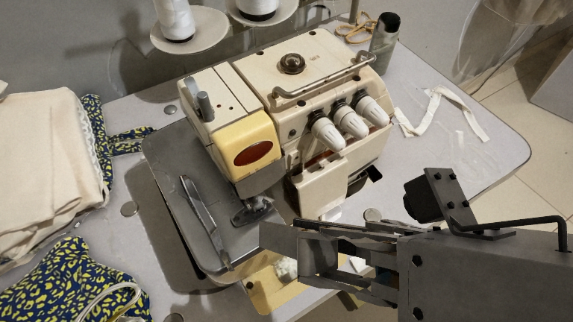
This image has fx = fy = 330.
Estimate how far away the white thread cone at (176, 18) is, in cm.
48.5
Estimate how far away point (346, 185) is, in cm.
45.2
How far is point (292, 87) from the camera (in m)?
0.347
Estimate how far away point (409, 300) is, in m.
0.150
